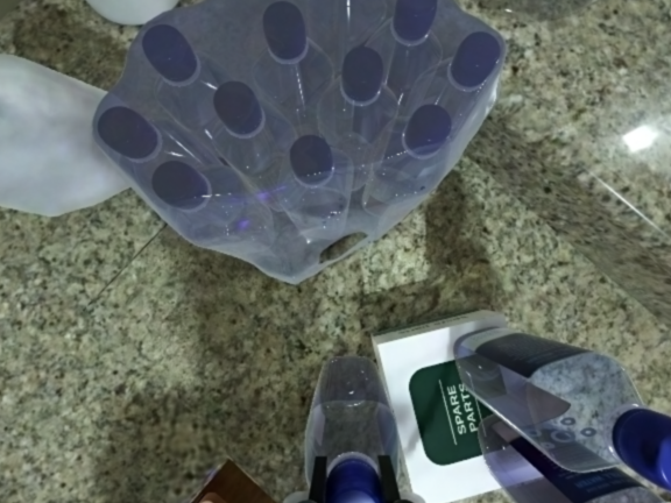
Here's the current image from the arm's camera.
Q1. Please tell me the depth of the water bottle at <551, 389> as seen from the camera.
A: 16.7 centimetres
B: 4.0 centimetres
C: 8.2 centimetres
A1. A: 16.7 centimetres

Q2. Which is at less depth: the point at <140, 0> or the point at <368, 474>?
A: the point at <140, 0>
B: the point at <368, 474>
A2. B: the point at <368, 474>

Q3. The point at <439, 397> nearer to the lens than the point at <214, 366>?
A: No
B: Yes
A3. B: Yes

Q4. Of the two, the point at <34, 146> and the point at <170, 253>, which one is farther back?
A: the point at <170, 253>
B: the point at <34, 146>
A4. A: the point at <170, 253>

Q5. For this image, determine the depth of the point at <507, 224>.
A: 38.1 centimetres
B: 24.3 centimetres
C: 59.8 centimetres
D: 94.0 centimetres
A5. A: 38.1 centimetres

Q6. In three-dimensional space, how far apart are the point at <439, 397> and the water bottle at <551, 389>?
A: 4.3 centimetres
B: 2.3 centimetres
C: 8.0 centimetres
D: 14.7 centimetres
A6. D: 14.7 centimetres

